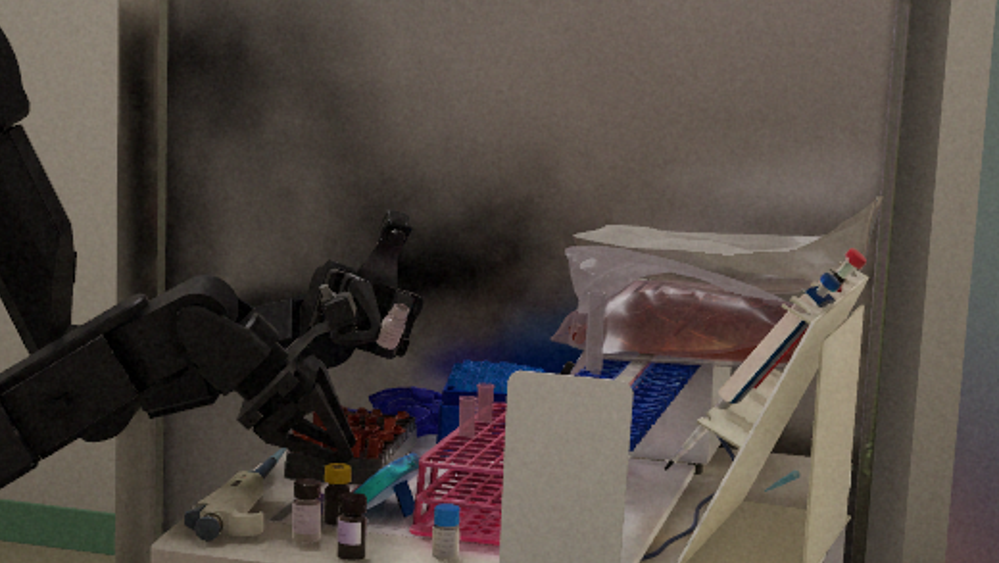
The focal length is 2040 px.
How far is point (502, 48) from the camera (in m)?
2.16
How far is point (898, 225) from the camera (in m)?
2.18
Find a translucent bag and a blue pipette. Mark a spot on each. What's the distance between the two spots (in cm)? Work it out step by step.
Translucent bag: pixel (790, 258), depth ≈ 182.7 cm
Blue pipette: pixel (786, 337), depth ≈ 166.5 cm
Offset in the image plane ≈ 7.5 cm
Depth offset = 182.7 − 166.5 = 16.2 cm
Total distance = √(offset in the image plane² + depth offset²) = √(7.5² + 16.2²) = 17.9 cm
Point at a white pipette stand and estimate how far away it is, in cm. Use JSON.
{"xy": [719, 554], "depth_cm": 174.4}
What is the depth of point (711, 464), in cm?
205.8
